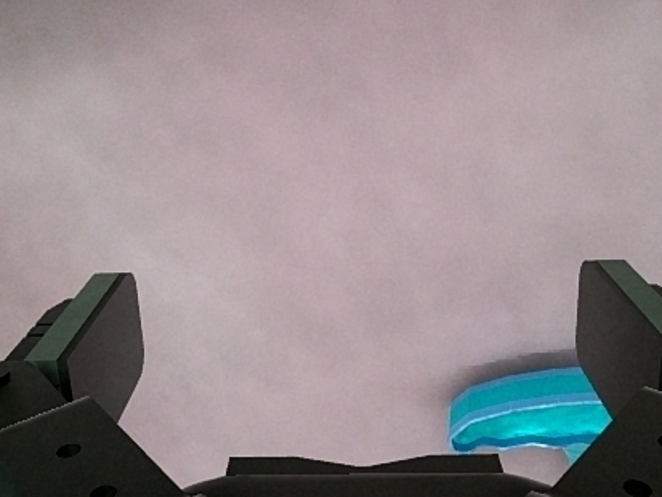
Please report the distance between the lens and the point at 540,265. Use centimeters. 26.4 centimeters.
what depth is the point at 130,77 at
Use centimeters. 25.8 centimeters.
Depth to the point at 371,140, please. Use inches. 10.0 inches.
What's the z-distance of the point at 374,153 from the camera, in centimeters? 25.5 centimeters.
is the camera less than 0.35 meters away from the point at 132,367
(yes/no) Yes.
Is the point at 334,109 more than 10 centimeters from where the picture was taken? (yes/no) Yes.
